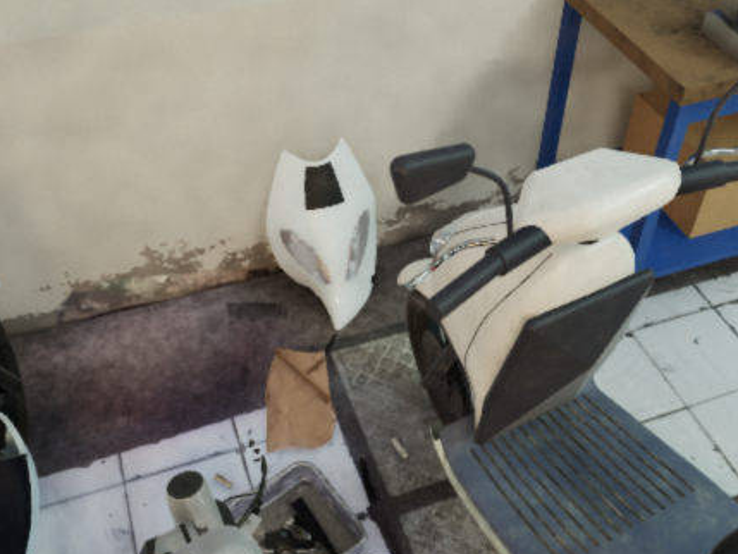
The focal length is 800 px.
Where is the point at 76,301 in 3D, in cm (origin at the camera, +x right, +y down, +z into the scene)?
(-86.1, 7.5, 241.5)

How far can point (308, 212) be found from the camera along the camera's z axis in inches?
92.46

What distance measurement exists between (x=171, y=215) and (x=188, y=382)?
476 mm

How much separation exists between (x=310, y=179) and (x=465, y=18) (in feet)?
2.022

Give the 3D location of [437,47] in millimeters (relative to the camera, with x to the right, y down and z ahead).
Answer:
(191, -633, 2228)

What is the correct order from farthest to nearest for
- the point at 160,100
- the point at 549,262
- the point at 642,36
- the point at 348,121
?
the point at 348,121
the point at 160,100
the point at 642,36
the point at 549,262

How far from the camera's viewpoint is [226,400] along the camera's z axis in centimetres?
225.2

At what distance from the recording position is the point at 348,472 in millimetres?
2078

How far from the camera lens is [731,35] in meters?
1.829

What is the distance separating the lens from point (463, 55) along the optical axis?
227.4 centimetres

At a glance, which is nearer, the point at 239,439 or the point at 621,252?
the point at 621,252

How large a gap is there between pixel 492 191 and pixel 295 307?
0.767m

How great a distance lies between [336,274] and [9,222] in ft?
2.921

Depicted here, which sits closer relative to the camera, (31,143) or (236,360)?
(31,143)

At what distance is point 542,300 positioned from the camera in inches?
51.35

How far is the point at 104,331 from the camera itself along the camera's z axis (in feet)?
8.013

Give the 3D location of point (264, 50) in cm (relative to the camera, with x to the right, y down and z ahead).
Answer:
(-26.4, -57.2, 206.8)

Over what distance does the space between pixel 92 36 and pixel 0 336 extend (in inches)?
31.38

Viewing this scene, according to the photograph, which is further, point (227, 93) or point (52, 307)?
point (52, 307)

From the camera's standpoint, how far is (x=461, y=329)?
4.937ft

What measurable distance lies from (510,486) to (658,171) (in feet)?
2.362

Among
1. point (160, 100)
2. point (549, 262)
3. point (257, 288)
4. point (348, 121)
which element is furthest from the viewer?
point (257, 288)

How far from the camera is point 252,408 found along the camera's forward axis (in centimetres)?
222.9
